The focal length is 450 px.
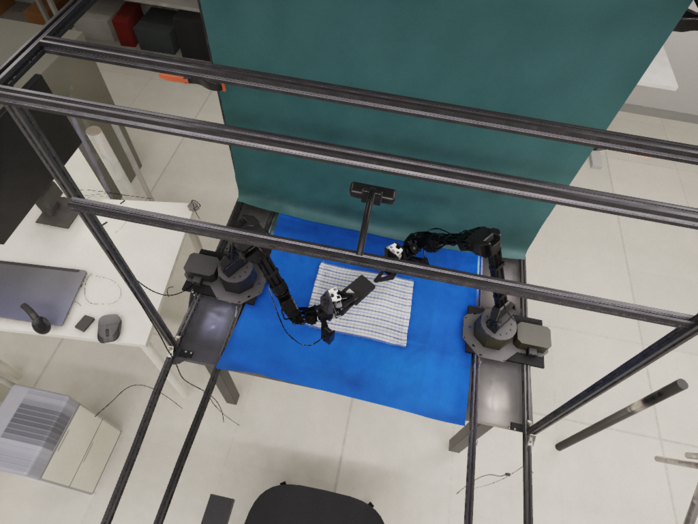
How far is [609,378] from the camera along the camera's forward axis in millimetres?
1007

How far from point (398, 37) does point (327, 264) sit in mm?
836

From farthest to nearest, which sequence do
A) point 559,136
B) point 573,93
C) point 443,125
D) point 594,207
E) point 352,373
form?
1. point 352,373
2. point 443,125
3. point 573,93
4. point 559,136
5. point 594,207

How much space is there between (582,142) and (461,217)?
3.401 ft

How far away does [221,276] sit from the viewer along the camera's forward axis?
5.120 feet

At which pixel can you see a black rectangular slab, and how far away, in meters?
(360, 284), 1.500 meters

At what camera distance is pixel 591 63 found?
114.1 cm

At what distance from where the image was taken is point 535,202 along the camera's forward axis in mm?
1565

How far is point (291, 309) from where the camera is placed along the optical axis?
1.36m

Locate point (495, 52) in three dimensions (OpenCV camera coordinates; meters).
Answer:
(0.386, -0.549, 1.171)

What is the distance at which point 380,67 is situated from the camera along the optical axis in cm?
127.3

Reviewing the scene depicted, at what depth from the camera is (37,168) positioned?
162.5 centimetres

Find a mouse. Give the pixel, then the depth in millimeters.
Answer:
(112, 333), 1518 millimeters

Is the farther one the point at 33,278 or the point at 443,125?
the point at 33,278

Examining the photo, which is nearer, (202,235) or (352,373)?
(202,235)

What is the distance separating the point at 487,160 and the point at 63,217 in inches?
64.69

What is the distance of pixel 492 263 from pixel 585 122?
1.567ft

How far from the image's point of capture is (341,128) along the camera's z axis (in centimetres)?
148.1

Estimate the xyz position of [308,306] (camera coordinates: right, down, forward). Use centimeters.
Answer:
(-14.8, 16.2, 162.1)
